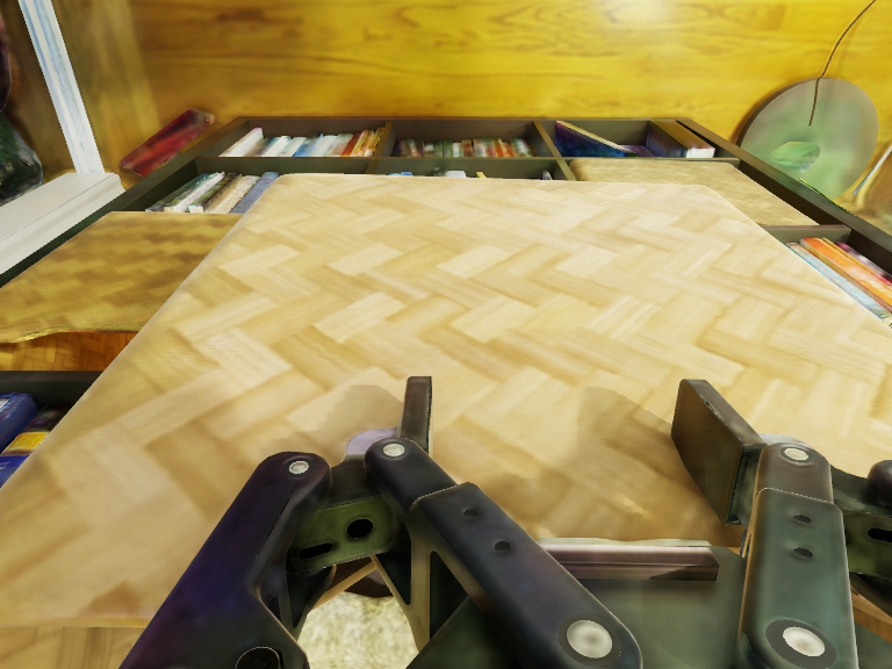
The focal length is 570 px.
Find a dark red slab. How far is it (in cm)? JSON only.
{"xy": [196, 120], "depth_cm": 137.0}
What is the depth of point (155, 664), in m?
0.069
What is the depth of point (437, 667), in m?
0.073
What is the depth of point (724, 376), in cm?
19.1
